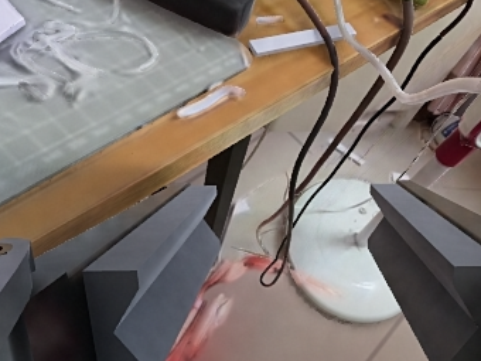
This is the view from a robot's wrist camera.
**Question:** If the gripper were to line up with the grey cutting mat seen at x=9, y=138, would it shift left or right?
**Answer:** From what I can see, left.

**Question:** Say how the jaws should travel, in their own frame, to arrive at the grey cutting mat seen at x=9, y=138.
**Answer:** The gripper should go 10.1cm left, 2.0cm up and 3.2cm forward.

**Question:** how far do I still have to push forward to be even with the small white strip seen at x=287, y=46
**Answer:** 10.8cm forward.

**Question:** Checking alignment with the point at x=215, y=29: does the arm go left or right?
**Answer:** My answer: left.

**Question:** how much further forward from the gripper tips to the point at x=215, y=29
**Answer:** Roughly 9.9cm ahead of the tips.

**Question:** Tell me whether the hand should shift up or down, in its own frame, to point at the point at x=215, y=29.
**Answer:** To aim directly at the point at x=215, y=29, the end effector must shift, in its own frame, up.

